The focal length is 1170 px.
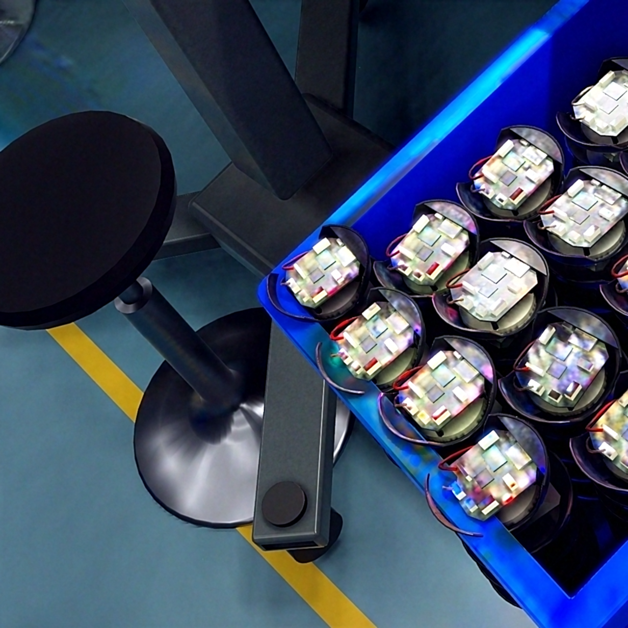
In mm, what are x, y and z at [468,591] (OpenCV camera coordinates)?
(189, 338, 1425)

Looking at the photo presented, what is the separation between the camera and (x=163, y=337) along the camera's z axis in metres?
1.460

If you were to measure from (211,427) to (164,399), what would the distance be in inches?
5.01

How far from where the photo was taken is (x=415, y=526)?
4.905 feet

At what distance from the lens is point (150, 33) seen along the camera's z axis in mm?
1381

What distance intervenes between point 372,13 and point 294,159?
0.599 metres

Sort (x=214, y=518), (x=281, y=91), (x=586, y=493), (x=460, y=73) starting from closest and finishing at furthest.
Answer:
(x=586, y=493) → (x=281, y=91) → (x=214, y=518) → (x=460, y=73)

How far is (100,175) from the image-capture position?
1268 mm

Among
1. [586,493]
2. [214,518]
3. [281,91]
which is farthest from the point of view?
[214,518]

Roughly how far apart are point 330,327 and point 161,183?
16.86 inches

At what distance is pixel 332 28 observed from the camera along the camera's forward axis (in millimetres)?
1819

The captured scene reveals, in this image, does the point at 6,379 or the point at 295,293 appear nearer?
the point at 295,293

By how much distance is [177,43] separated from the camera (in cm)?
132.2

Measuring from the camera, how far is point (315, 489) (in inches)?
55.50

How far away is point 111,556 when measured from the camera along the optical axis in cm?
164.0

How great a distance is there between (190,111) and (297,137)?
0.599 metres

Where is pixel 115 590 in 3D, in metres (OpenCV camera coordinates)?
(-0.274, 0.381, 1.609)

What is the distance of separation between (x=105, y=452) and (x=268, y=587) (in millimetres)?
360

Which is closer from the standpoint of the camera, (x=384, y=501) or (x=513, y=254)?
(x=513, y=254)

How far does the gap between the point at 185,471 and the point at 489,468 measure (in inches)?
37.82

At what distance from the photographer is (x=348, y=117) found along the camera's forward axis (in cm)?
168.6

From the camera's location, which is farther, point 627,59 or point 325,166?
point 325,166

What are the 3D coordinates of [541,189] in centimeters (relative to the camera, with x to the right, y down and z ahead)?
(16.8, -9.2, 86.5)
